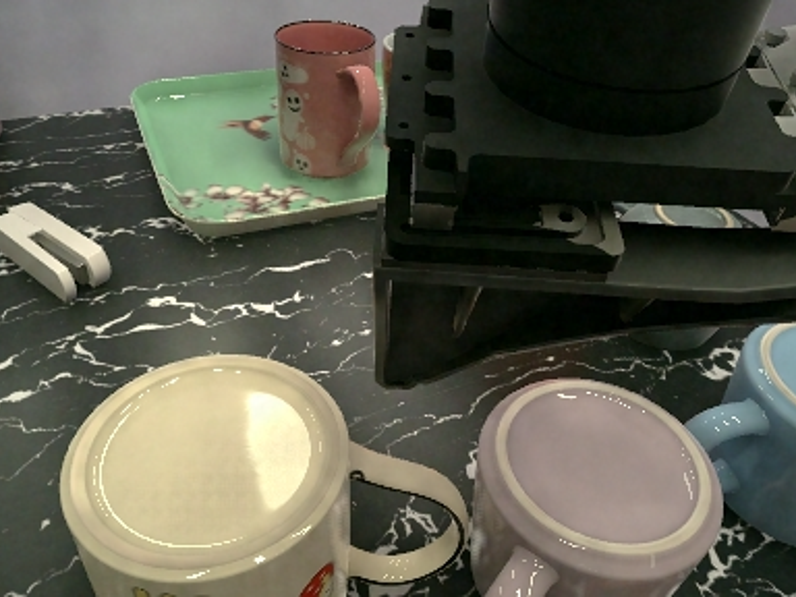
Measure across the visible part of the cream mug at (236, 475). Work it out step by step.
Real size ≈ 14.2 cm
Edge pixels: (60, 475), (443, 475)
Size in the image = 443 - 60 = 383 px
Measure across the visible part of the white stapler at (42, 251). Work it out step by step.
Real size ≈ 4.3 cm
Edge pixels: (27, 271), (65, 224)
Size in the image = √((65 - 27)² + (271 - 224)²) = 60 px
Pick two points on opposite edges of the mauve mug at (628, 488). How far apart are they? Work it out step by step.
Real size ≈ 10.2 cm
Edge pixels: (474, 488), (721, 488)
Size in the image = 721 - 474 = 247 px
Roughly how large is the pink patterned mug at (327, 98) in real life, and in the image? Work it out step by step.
Real size ≈ 14.2 cm
Edge pixels: (324, 21), (332, 177)
Size in the image = √((332 - 324)² + (177 - 21)²) = 156 px
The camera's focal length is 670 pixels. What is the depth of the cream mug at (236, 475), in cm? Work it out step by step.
Distance = focal length · real size / size in the image = 670 · 14.2 / 383 = 24.8 cm
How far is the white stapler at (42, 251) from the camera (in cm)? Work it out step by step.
Distance = focal length · real size / size in the image = 670 · 4.3 / 60 = 48.0 cm
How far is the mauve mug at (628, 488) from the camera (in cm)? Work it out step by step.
Distance = focal length · real size / size in the image = 670 · 10.2 / 247 = 27.7 cm
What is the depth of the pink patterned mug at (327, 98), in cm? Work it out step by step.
Distance = focal length · real size / size in the image = 670 · 14.2 / 156 = 61.0 cm
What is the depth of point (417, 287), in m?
0.179
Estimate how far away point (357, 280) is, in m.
0.514
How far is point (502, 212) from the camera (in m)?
0.146
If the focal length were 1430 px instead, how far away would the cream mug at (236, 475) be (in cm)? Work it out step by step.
Distance = focal length · real size / size in the image = 1430 · 14.2 / 383 = 53.0 cm
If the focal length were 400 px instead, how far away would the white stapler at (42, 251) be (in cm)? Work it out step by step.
Distance = focal length · real size / size in the image = 400 · 4.3 / 60 = 28.7 cm
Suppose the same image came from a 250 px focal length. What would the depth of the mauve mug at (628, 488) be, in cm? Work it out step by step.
Distance = focal length · real size / size in the image = 250 · 10.2 / 247 = 10.3 cm
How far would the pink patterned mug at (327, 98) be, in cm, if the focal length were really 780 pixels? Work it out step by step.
Distance = focal length · real size / size in the image = 780 · 14.2 / 156 = 71.0 cm
